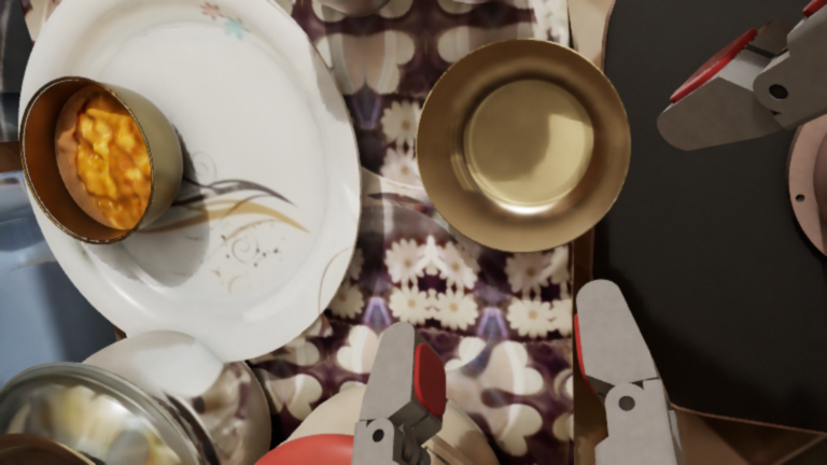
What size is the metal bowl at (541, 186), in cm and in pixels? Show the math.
Actual size ≈ 12.6 cm
Edges: (523, 37), (523, 252)
Apparent size = 252 - 37 = 215 px
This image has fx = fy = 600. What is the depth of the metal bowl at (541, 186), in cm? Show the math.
Depth = focal length · actual size / apparent size = 600 · 12.6 / 215 = 35.2 cm
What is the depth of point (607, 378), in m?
0.233
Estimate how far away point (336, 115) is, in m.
0.388
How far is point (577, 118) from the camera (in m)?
0.370
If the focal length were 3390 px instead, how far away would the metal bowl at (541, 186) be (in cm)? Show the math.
Depth = focal length · actual size / apparent size = 3390 · 12.6 / 215 = 198.7 cm
